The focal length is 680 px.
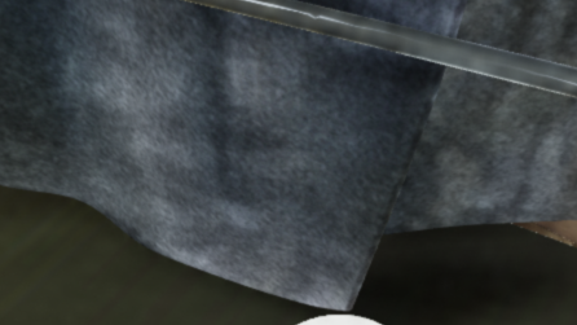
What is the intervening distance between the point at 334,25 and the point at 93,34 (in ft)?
0.43

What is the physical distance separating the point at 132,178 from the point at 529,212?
202 mm

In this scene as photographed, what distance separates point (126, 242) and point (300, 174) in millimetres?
171

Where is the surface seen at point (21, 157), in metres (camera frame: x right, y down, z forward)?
(-0.132, -0.002, 0.347)

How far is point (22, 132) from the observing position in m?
0.33

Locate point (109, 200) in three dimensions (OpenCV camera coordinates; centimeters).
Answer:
(-9.1, 1.9, 35.0)

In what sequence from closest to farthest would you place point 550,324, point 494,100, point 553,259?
1. point 494,100
2. point 550,324
3. point 553,259

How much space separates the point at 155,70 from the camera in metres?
0.26

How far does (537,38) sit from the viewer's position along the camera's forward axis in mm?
276

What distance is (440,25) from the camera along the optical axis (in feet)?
0.58

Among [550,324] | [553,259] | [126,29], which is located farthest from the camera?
[553,259]

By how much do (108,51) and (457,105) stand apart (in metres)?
0.15

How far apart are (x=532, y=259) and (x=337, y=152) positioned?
0.18 meters

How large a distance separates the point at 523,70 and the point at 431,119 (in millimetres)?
151

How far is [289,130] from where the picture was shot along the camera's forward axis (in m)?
0.23

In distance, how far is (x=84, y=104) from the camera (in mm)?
308

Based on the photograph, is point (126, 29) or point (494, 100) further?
point (494, 100)

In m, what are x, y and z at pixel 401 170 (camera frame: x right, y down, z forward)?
(0.036, 0.003, 0.215)

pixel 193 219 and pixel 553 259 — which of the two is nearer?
pixel 193 219

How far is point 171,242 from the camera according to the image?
0.34 meters

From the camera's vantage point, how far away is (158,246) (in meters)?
0.34

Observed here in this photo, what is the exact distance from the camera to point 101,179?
0.34m
